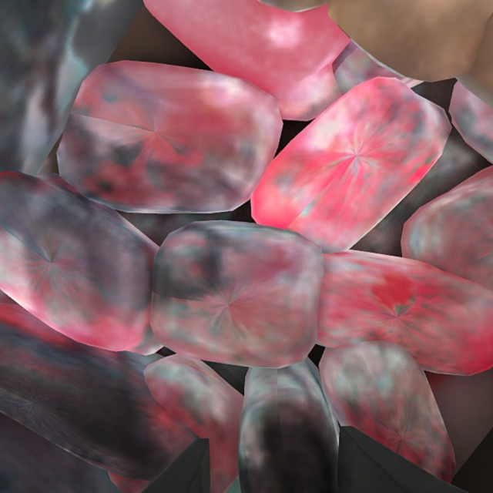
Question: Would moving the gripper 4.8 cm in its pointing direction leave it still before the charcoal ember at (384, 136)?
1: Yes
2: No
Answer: 2

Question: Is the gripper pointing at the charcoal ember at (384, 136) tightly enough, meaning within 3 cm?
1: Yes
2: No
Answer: 2

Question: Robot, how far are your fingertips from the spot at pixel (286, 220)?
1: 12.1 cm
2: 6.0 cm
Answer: 2

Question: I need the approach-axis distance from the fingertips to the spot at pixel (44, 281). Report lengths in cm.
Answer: 2.5 cm

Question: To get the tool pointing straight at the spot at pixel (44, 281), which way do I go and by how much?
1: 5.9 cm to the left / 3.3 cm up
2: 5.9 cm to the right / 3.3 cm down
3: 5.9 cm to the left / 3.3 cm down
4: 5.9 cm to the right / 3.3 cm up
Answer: 1

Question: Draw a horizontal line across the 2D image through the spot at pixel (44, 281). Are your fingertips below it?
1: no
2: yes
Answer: 2

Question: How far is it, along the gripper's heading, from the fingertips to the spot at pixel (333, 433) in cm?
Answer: 1.1 cm

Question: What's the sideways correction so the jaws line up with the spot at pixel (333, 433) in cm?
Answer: 1.6 cm to the right

